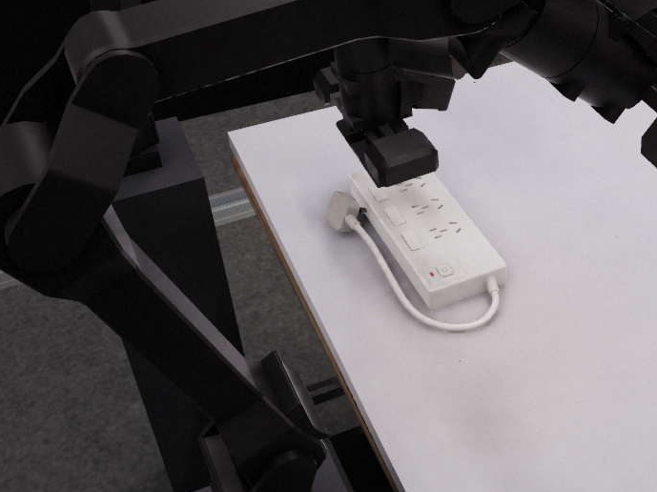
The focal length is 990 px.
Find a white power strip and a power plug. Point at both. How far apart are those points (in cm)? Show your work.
White power strip: at (433, 268), depth ≈ 97.3 cm
Power plug: at (346, 214), depth ≈ 103.5 cm
Gap in the image plane ≈ 10.8 cm
Depth gap = 103.5 - 97.3 = 6.2 cm
Total distance = √(gap in the image plane² + depth gap²) = √(10.8² + 6.2²) = 12.5 cm
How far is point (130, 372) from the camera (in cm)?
173.5
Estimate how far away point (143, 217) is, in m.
1.133
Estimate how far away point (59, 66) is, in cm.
50.0
